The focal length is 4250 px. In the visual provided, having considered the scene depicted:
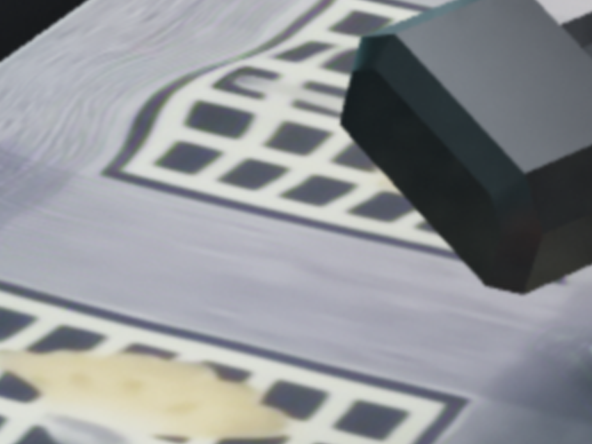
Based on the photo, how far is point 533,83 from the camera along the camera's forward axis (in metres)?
0.86

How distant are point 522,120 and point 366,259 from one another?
0.19 m

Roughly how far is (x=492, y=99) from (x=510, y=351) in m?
0.15

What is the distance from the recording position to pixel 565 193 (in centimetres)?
84.8

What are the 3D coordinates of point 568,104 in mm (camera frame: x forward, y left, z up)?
(858, -55, 24)

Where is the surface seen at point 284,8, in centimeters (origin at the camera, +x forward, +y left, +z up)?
(115.1, 0.3, 5.8)

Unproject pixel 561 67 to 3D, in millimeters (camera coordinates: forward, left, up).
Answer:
(865, -54, 31)

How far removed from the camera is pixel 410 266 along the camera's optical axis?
1034 millimetres

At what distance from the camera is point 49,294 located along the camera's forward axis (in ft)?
3.38

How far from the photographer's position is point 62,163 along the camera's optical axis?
108.2 centimetres

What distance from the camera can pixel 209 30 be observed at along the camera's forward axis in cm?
114.1

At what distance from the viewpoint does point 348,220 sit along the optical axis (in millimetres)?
1054

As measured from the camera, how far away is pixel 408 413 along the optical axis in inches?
38.58

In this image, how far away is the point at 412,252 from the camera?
104.0cm
